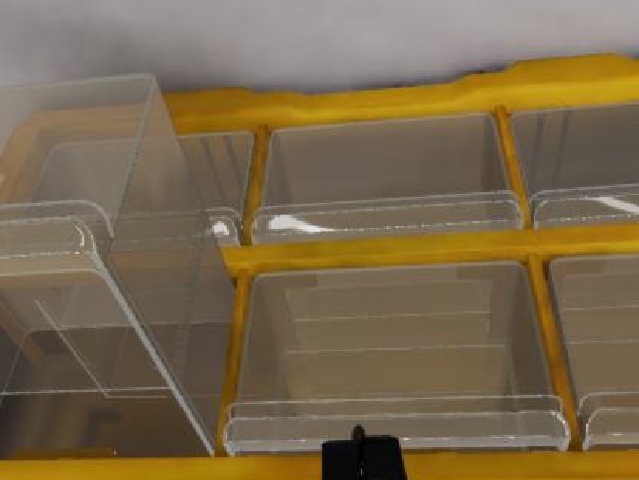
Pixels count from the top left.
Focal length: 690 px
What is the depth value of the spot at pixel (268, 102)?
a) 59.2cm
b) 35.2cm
b) 35.2cm
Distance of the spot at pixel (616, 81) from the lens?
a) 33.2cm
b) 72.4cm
a) 33.2cm
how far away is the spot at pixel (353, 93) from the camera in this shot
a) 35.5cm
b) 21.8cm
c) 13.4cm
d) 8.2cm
a) 35.5cm
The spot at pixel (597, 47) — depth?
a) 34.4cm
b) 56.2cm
a) 34.4cm
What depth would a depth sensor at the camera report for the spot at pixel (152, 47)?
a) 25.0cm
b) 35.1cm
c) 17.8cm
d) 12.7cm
b) 35.1cm
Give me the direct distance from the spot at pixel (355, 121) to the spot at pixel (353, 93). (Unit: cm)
1.5cm
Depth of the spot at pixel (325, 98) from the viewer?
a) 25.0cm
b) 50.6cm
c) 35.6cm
c) 35.6cm
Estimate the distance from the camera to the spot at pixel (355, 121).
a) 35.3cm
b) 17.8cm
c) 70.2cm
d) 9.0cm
a) 35.3cm
